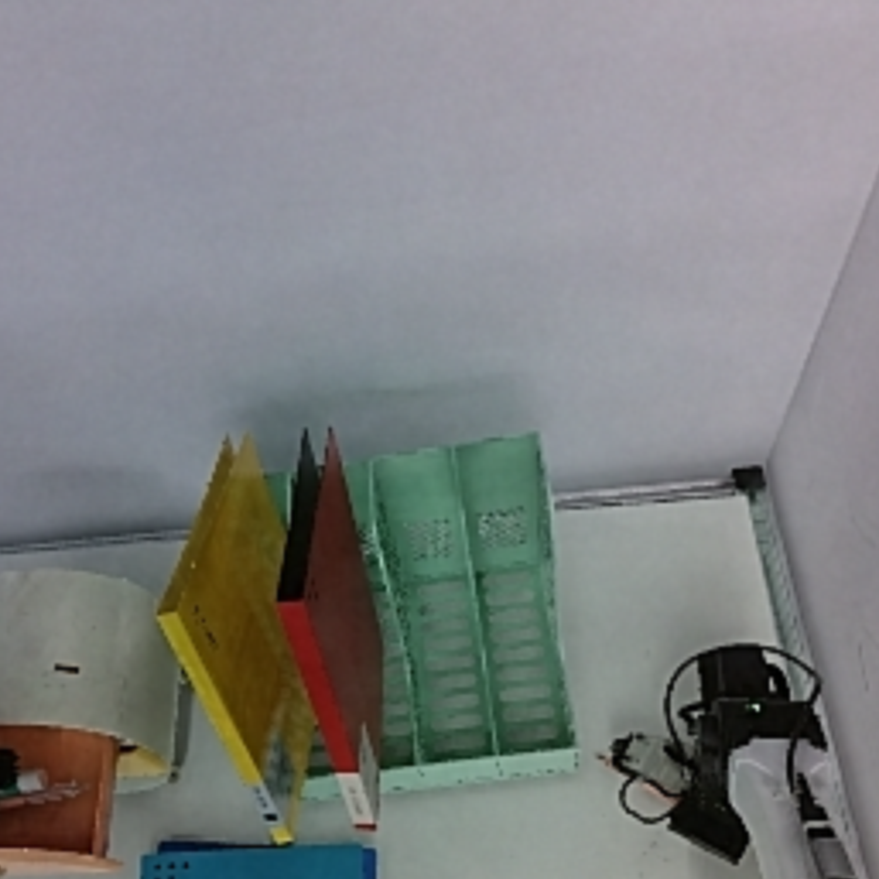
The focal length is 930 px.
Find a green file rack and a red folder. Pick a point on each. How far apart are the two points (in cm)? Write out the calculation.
Green file rack: pixel (483, 480), depth: about 93.2 cm
Red folder: pixel (333, 682), depth: about 75.6 cm
Gap in the image plane: about 23.2 cm
Depth gap = 93.2 - 75.6 = 17.6 cm
Total distance = sqrt(gap in the image plane^2 + depth gap^2) = sqrt(23.2^2 + 17.6^2) = 29.1 cm
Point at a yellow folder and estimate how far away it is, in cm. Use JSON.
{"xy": [247, 658], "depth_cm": 82.0}
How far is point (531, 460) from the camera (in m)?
0.91
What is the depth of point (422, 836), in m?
0.99
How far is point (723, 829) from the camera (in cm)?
82.4
